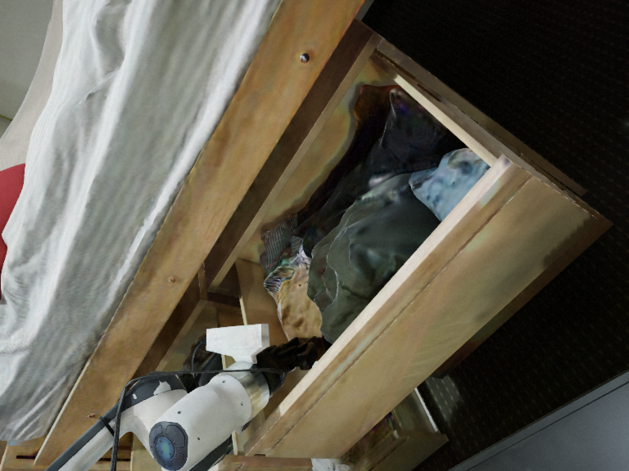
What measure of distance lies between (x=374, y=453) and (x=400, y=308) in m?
0.738

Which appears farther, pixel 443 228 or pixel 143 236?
pixel 143 236

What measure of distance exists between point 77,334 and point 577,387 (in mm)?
1127

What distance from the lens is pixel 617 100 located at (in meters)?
1.142

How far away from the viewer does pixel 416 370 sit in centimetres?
69.1

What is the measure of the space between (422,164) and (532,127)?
76.9 centimetres

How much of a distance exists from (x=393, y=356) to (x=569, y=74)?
111.2cm

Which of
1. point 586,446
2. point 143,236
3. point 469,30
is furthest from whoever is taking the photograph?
point 469,30

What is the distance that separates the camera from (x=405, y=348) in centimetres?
64.2

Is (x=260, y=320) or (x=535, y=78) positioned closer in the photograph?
(x=260, y=320)

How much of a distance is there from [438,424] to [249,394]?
0.833 meters

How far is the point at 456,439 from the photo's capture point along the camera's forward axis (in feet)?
4.016

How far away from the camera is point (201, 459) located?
0.633 meters

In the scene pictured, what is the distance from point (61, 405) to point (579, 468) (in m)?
1.108

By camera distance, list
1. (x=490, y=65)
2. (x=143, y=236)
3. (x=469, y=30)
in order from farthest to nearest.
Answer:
(x=469, y=30) → (x=490, y=65) → (x=143, y=236)

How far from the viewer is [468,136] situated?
57.6 centimetres

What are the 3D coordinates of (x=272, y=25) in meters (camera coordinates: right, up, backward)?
(-0.061, 0.306, -0.632)

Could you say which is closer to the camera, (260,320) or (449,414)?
(260,320)

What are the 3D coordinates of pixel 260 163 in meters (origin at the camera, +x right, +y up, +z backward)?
(-0.097, 0.128, -0.768)

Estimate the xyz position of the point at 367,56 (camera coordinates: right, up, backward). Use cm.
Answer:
(9.3, 31.5, -76.2)

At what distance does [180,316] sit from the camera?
1.119 metres

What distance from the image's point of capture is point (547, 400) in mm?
1060

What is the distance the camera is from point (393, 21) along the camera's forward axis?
2.175 m
